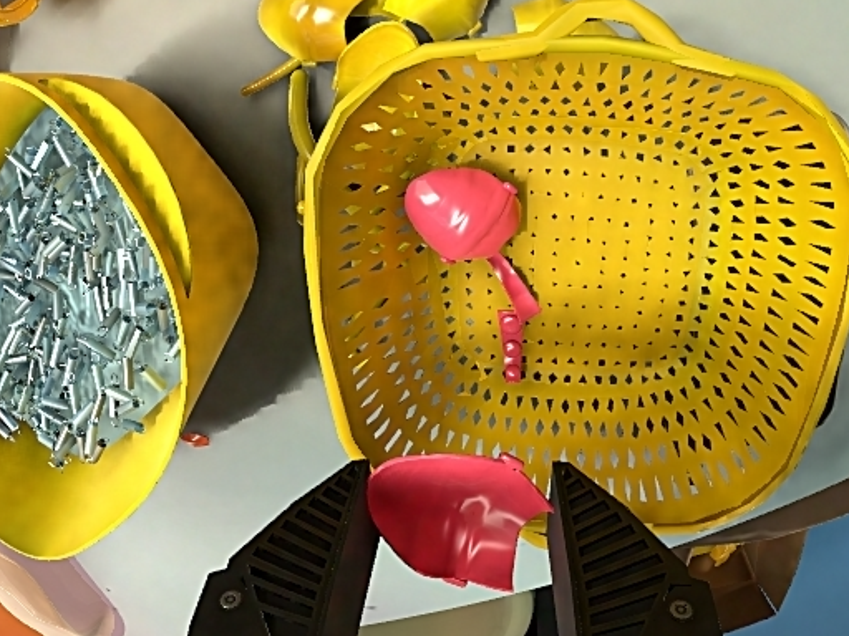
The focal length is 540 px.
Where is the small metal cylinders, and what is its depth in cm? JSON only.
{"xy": [50, 293], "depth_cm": 18.6}
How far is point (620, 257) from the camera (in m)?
0.215
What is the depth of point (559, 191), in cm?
20.3
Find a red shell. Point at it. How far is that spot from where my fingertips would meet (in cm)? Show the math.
Where the fingertips would meet: at (462, 494), depth ~ 14.5 cm
Red shell: at (480, 504), depth ~ 14.6 cm
Forward = object depth - fingertip depth = 14.6 - 14.5 = 0.1 cm
Right of the fingertips ~ 0.5 cm
Down from the fingertips ~ 0.3 cm
Total distance = sqrt(forward**2 + right**2 + down**2) = sqrt(0.1**2 + 0.5**2 + 0.3**2) = 0.6 cm
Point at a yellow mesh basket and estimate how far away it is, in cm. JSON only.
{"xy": [349, 111], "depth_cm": 13.1}
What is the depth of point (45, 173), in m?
0.154
